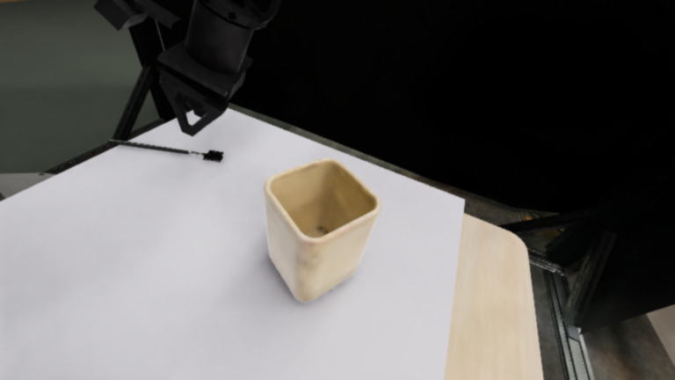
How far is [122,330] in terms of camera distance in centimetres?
22.6

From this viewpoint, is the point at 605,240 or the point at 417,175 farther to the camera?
the point at 417,175

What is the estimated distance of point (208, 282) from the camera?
265 mm

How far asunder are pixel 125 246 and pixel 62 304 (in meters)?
0.064

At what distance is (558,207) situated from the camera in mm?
1452

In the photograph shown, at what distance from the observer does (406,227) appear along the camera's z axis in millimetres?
354

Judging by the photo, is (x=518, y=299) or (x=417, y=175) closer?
(x=518, y=299)

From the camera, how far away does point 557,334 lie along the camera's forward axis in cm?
98.6

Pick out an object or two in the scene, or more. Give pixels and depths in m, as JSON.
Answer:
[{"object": "beige square cup", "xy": [311, 256], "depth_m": 0.199}, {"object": "eyebrow comb brush", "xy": [215, 156], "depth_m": 0.395}]

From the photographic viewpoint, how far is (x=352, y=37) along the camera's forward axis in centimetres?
128.0

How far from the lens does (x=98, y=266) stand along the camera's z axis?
0.858 feet

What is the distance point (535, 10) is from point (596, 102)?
43.6cm

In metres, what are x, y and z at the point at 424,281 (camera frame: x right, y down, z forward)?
(0.097, 0.102, 0.300)

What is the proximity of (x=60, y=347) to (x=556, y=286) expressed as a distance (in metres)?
1.483

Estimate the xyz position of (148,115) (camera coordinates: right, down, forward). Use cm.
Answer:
(-114.3, -44.8, 161.5)

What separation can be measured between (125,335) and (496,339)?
1.159ft

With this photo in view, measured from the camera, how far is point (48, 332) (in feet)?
0.714

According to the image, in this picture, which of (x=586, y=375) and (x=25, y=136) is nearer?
(x=586, y=375)
